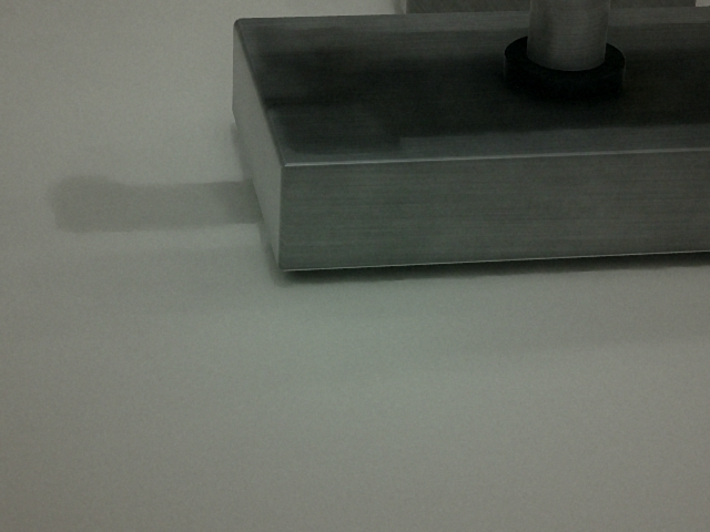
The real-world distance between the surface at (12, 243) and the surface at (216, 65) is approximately 11.1 cm.
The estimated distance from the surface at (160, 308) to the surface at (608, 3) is 12.4 cm.
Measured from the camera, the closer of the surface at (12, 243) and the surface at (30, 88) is the surface at (12, 243).
